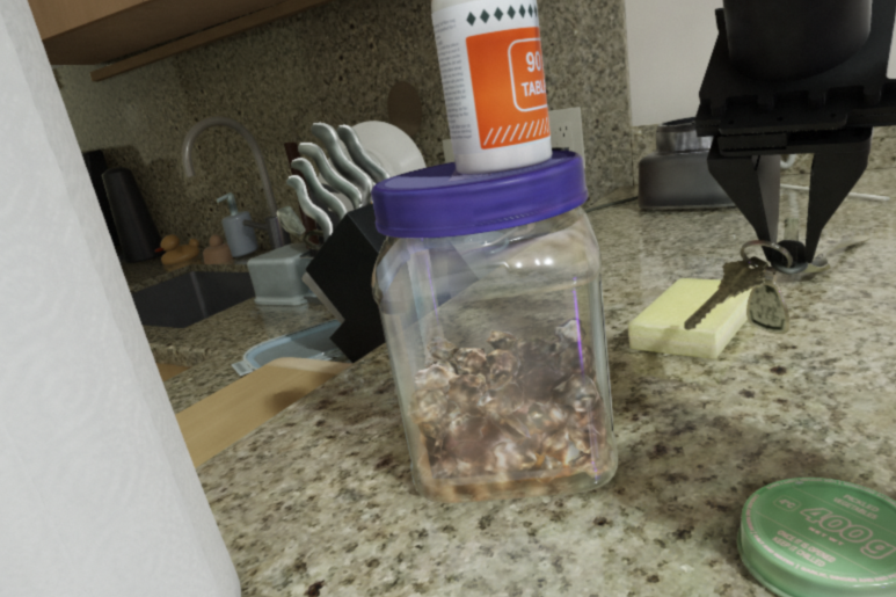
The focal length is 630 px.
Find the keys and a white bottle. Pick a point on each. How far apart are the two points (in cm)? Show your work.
Keys: pixel (767, 307), depth ≈ 36.4 cm
White bottle: pixel (489, 132), depth ≈ 29.9 cm
Gap in the image plane ≈ 18.3 cm
Depth gap = 36.4 − 29.9 = 6.5 cm
Distance = √(gap in the image plane² + depth gap²) = √(18.3² + 6.5²) = 19.4 cm
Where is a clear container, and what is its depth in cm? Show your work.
Pixel: (516, 321)
Opposite edges: (394, 378), (607, 344)
Span in the image = √((607 − 394)² + (378 − 344)²) = 216 px
Physical span ≈ 10.9 cm
Depth = focal length × physical span / span in the image = 630 × 10.9 / 216 = 31.8 cm
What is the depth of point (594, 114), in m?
1.160
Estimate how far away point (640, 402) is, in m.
0.423
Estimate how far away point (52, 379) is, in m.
0.209
